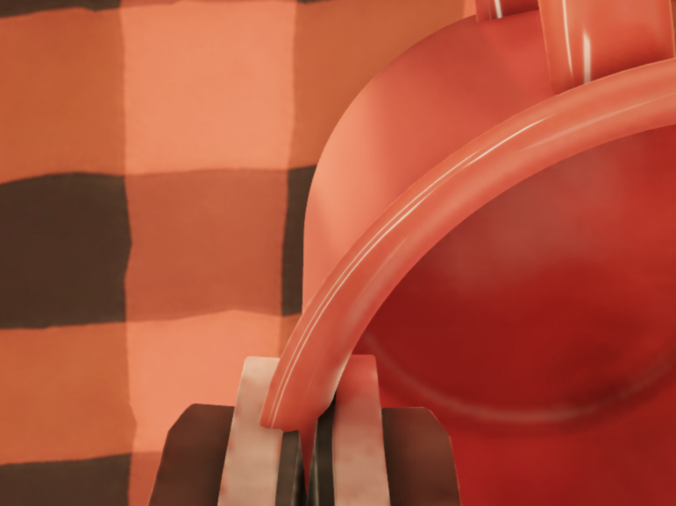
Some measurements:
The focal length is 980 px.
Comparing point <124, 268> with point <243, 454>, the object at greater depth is point <124, 268>.
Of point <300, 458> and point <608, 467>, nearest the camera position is point <300, 458>.
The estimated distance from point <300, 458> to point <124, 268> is 17 centimetres.
